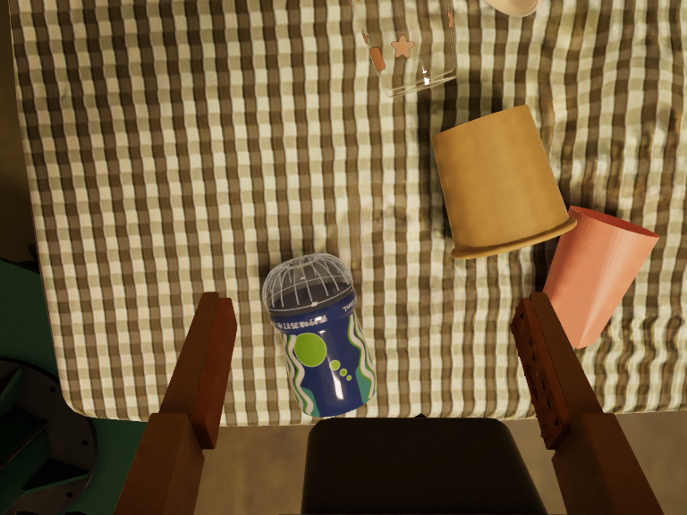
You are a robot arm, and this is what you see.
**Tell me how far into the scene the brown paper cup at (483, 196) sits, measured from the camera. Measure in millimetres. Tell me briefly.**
349 mm or so.

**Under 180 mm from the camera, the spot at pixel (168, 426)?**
Yes.

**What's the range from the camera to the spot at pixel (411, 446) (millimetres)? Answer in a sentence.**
It's roughly 56 mm from the lens.

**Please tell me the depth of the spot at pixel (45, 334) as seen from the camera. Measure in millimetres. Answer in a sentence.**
I'd estimate 690 mm.

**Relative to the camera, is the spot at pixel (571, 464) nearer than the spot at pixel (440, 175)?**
Yes.

